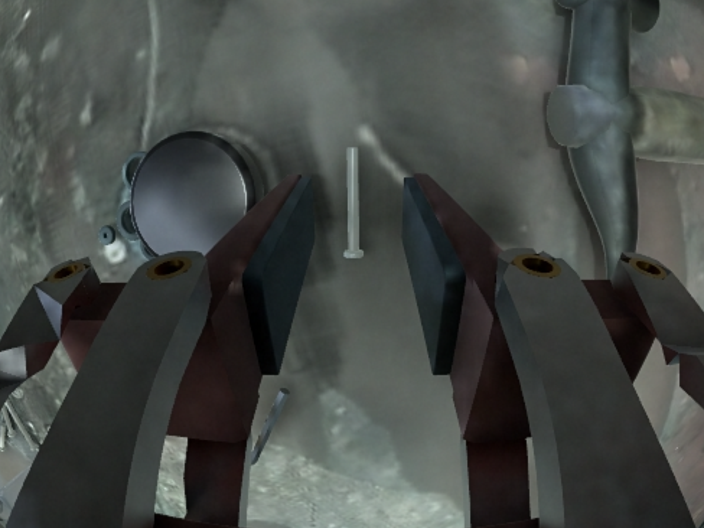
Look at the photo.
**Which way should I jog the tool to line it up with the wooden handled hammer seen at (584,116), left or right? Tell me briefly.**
Right, as far as I can tell.

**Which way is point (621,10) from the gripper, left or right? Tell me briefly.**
Point (621,10)? right.

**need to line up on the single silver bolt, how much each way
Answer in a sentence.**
Shift 0.1 centimeters left and 0.6 centimeters up.

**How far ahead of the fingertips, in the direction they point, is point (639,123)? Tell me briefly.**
About 0.5 centimeters along the axis.

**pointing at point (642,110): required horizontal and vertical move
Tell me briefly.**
9.5 centimeters right and 4.0 centimeters up, roughly.

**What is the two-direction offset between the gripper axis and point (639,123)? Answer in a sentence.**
To center point (639,123) on the tool axis, the gripper moves 9.4 centimeters right and 3.5 centimeters up.

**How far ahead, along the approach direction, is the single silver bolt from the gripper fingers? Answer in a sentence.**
The single silver bolt is 2.0 centimeters ahead.

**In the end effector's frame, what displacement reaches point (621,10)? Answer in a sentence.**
Go 9.1 centimeters right, 7.6 centimeters up and 1.8 centimeters forward.

